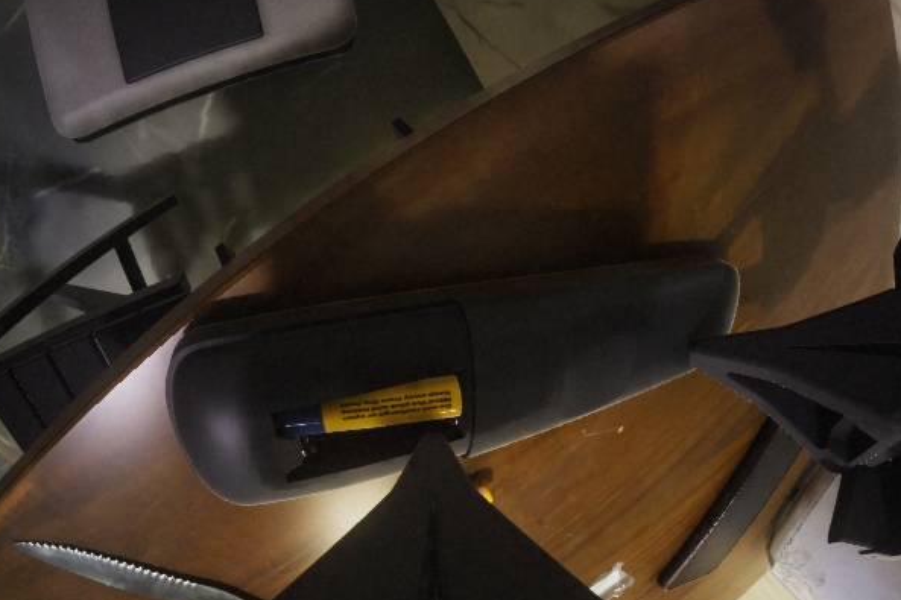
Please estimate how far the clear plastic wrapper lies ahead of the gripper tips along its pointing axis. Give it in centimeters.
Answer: Looks like 6.8cm.
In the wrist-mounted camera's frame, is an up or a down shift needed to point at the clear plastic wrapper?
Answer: Down, toward the clear plastic wrapper.
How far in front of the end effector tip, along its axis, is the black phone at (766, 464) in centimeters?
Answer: The black phone: 9.7cm.
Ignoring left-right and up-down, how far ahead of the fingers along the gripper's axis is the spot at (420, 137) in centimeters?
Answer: 3.7cm.
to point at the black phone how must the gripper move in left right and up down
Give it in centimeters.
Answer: Move 22.4cm right and 12.2cm down.
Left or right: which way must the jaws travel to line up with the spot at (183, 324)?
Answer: Left, that's it.
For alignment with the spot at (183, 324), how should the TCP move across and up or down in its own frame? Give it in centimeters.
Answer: Move 6.4cm left and 3.2cm up.
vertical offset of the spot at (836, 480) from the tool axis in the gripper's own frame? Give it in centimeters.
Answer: You'd move 19.1cm down.
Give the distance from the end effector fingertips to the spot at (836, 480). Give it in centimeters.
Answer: 43.2cm from the fingertips.
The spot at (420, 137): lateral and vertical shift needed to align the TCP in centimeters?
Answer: Move the gripper 0.3cm left and 7.2cm up.
